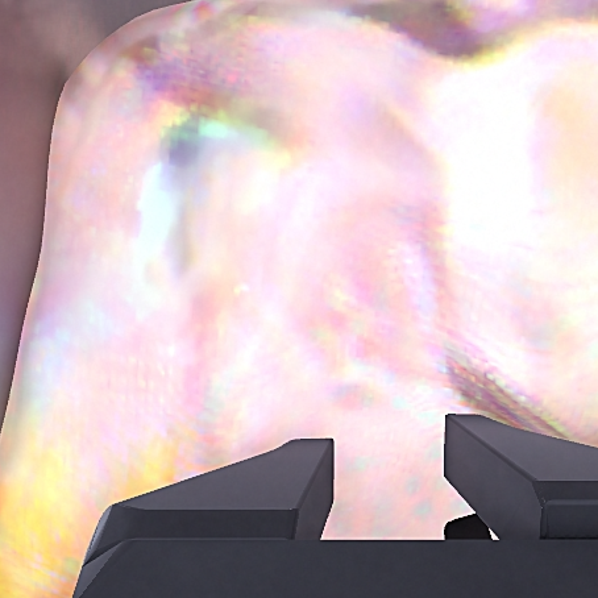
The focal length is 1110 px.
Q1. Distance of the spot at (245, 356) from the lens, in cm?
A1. 15.0 cm

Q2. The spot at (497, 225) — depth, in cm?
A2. 14.8 cm

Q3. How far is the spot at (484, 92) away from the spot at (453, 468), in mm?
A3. 52 mm

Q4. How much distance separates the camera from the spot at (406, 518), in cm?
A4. 16.3 cm

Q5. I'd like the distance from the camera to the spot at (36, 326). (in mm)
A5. 167 mm

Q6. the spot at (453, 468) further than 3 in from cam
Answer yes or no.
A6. Yes

